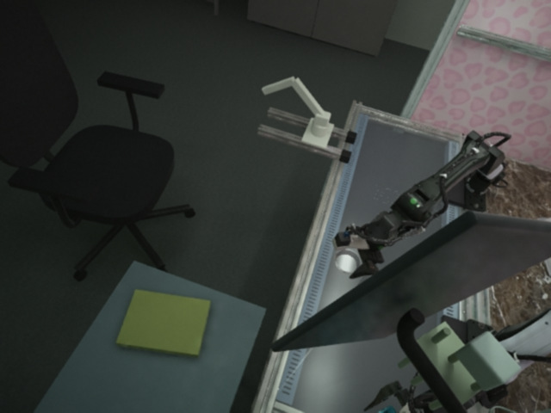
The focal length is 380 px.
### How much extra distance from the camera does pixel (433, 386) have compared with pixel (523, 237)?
~3 inches

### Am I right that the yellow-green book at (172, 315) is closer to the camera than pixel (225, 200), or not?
yes

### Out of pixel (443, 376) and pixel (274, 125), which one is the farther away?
pixel (274, 125)

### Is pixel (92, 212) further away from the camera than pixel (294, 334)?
yes

